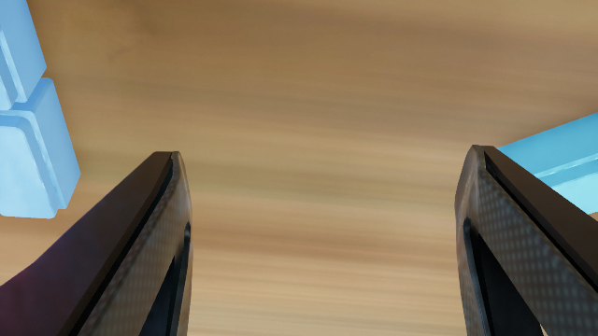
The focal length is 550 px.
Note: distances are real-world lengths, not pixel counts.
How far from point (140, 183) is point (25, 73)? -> That's roughly 8.6cm.
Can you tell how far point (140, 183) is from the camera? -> 7.6cm from the camera.
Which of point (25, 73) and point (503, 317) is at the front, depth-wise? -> Closer: point (503, 317)
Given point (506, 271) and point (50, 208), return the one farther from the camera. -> Point (50, 208) is further.
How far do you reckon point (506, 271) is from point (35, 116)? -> roughly 12.7cm
